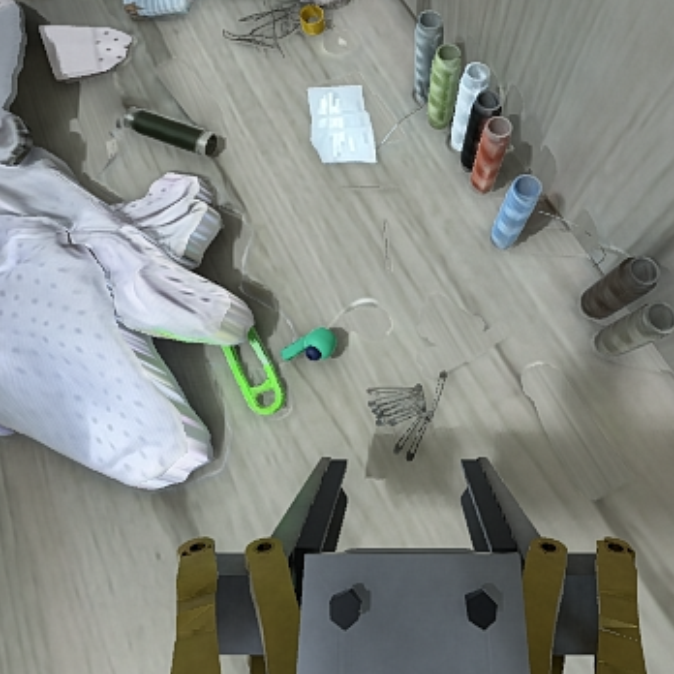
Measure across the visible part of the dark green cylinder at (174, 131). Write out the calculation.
Real span ~ 6.3 cm
Edge pixels: (124, 115), (216, 146)
Span in pixels = sqrt((216 - 124)**2 + (146 - 115)**2) = 97 px
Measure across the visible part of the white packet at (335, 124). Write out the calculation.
Real span ~ 4.1 cm
Edge pixels: (311, 127), (371, 122)
Span in pixels = sqrt((371 - 311)**2 + (127 - 122)**2) = 60 px
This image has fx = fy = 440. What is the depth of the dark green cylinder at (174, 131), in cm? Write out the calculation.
Distance from the camera = focal length * real span / span in pixels = 440 * 6.3 / 97 = 28.6 cm
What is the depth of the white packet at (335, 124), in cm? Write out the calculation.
Distance from the camera = focal length * real span / span in pixels = 440 * 4.1 / 60 = 30.1 cm
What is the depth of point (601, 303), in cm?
23.5
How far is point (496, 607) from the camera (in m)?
0.051
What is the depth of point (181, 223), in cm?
24.9
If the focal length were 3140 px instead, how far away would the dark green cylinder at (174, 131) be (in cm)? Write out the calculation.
Distance from the camera = focal length * real span / span in pixels = 3140 * 6.3 / 97 = 203.9 cm
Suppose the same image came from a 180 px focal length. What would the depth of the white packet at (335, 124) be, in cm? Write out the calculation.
Distance from the camera = focal length * real span / span in pixels = 180 * 4.1 / 60 = 12.3 cm
